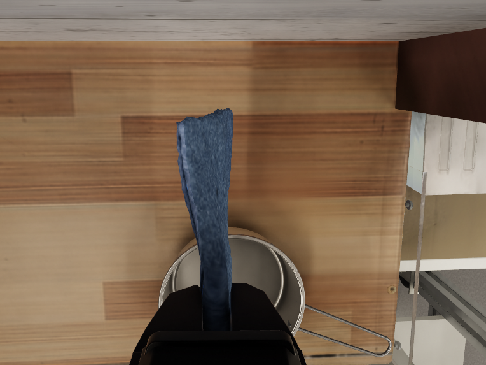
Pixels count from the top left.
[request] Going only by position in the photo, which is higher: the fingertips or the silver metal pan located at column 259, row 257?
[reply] the silver metal pan located at column 259, row 257
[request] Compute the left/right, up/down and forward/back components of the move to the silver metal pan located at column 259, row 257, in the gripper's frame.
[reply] right: 3.1 centimetres, down: 4.9 centimetres, forward: 16.8 centimetres
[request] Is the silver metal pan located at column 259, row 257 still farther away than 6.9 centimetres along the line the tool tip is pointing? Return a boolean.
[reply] true
